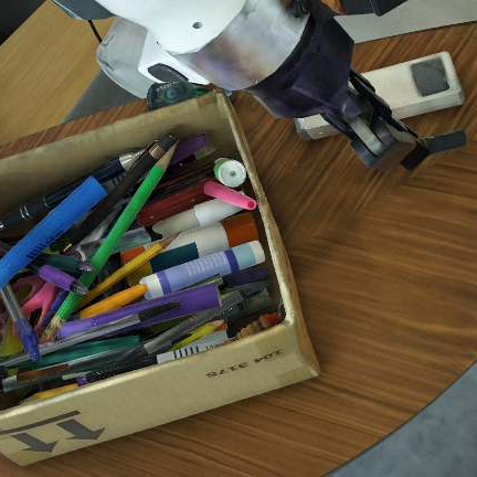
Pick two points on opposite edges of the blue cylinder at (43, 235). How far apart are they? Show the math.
Real size ≈ 9.2 cm
Edge pixels: (6, 269), (99, 184)
Size in pixels = √((99 - 6)² + (269 - 184)²) = 126 px
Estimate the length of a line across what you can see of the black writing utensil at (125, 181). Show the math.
Real size ≈ 12.4 cm
Edge pixels: (62, 250), (170, 133)
Size in pixels = √((170 - 62)² + (250 - 133)²) = 159 px
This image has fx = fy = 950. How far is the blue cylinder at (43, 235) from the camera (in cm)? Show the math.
Distance = focal length · real size / size in pixels = 950 · 9.2 / 126 = 69.4 cm
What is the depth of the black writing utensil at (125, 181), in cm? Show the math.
Distance = focal length · real size / size in pixels = 950 · 12.4 / 159 = 74.1 cm
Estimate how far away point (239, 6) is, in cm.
53.8
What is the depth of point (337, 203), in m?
0.76
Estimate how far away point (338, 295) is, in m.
0.72
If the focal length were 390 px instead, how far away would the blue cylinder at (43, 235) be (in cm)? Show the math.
Distance = focal length · real size / size in pixels = 390 · 9.2 / 126 = 28.5 cm
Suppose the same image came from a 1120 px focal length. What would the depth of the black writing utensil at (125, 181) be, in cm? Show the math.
Distance = focal length · real size / size in pixels = 1120 · 12.4 / 159 = 87.3 cm
